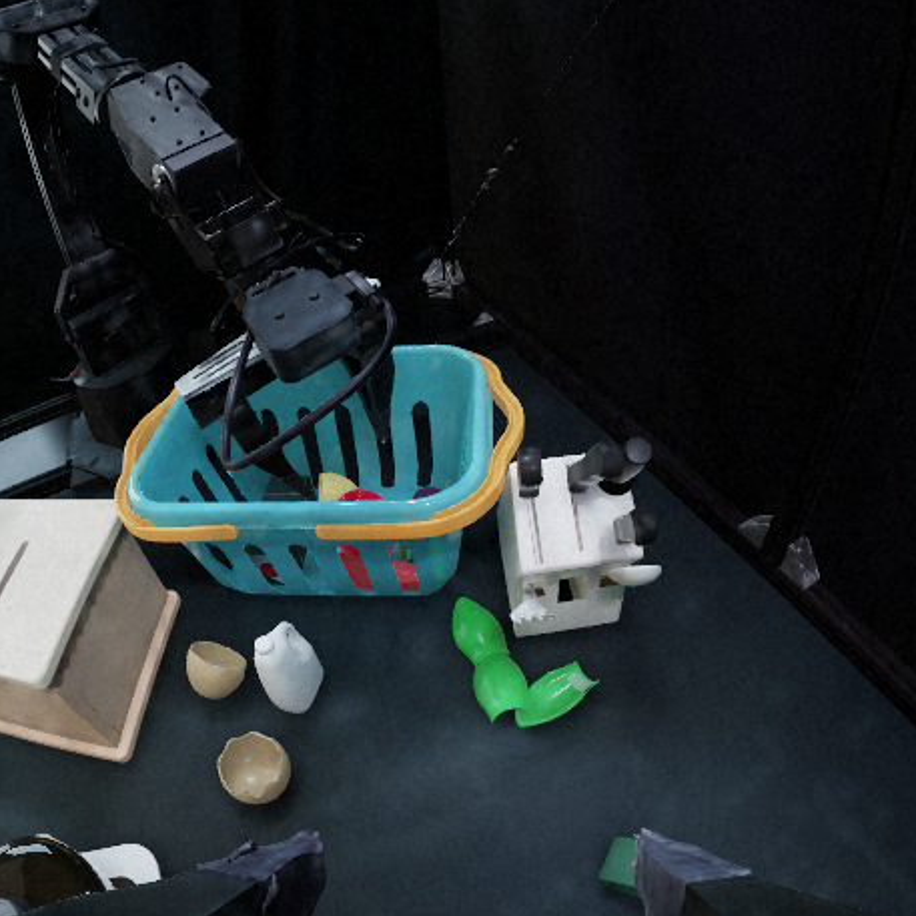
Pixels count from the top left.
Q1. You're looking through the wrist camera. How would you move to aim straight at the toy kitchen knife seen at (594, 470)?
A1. Move 1.9 in to the right and 2.3 in up.

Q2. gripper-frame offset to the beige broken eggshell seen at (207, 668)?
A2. In gripper coordinates, the offset from the fingertips to the beige broken eggshell seen at (207, 668) is 7.4 in to the left, 2.9 in down and 8.9 in forward.

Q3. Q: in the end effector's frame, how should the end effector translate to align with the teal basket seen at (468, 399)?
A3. Move 1.0 in to the left and 3.7 in up.

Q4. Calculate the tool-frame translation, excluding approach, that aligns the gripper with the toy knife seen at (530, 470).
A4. Needs 0.6 in to the right and 2.4 in up to point at the toy knife seen at (530, 470).

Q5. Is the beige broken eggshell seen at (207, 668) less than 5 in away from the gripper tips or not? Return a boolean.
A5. false

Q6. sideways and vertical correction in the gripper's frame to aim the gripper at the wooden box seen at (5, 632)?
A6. To center the wooden box seen at (5, 632) on the tool axis, the gripper moves 11.8 in to the left and 1.6 in down.

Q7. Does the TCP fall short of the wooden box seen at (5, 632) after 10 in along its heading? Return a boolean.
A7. false

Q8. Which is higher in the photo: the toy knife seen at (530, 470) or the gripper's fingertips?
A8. The toy knife seen at (530, 470) is higher in the photo.

